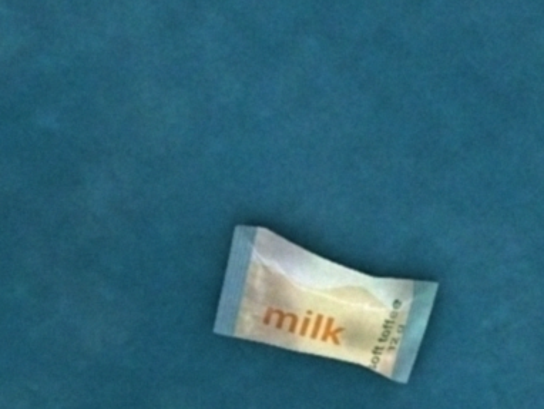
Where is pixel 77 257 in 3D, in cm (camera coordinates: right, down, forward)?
(-6.7, 1.9, 28.5)

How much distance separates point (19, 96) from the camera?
0.868ft

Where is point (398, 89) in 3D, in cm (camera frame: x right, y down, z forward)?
(3.9, -3.6, 25.4)

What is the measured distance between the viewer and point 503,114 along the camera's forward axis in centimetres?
25.4

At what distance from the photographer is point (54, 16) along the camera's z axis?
0.254 metres

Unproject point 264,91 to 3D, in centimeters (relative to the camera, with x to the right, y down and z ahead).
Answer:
(-0.2, -3.5, 25.8)

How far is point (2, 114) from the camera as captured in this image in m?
0.267

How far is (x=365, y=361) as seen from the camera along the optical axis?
277 millimetres

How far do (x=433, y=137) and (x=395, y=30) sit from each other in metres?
0.036

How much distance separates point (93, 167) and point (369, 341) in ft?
0.357

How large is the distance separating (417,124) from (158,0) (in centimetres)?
8.8

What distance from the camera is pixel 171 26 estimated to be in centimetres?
25.2

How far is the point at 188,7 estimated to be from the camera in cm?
25.0

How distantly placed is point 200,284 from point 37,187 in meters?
0.063

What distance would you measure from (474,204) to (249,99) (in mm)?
81

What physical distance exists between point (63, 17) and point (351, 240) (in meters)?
0.115

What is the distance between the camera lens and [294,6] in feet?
0.811

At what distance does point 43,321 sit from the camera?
29.6 cm
